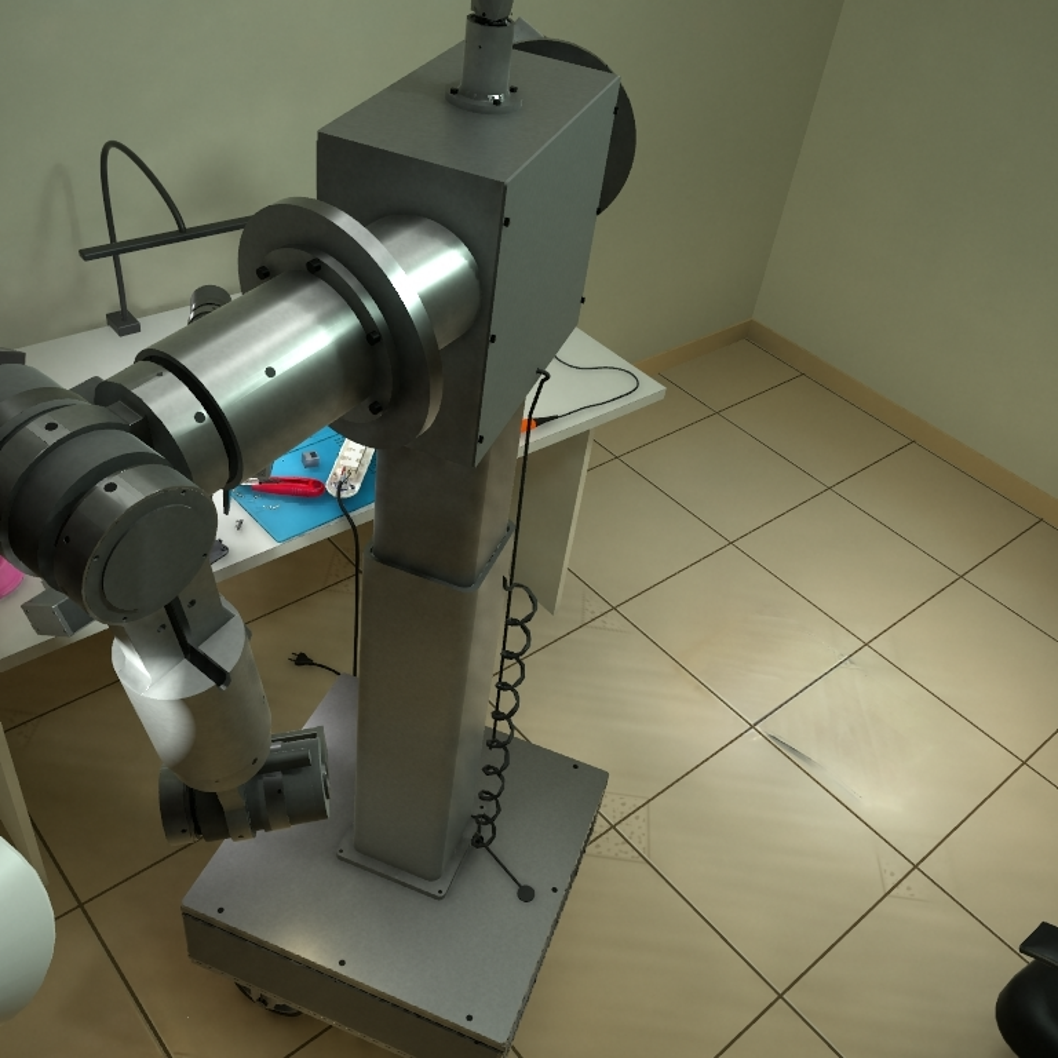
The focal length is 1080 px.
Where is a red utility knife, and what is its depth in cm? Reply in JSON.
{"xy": [299, 489], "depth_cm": 177.9}
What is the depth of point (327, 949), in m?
1.582
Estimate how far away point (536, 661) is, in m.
2.623
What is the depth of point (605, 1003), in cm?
199.7
